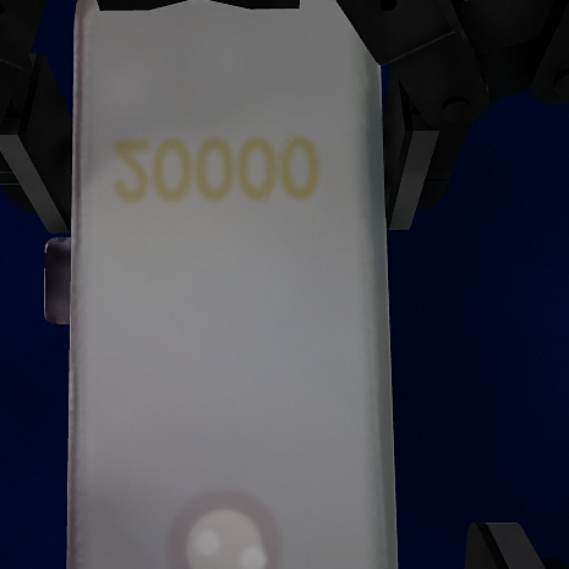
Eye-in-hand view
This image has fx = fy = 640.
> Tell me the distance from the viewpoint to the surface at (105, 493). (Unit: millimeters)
136
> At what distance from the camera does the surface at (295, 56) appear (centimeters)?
14.7
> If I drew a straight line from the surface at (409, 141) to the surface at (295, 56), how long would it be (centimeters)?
3.9
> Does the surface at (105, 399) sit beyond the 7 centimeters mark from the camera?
Yep
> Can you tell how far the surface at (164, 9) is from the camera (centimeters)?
14.8
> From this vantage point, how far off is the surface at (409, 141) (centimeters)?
12.6
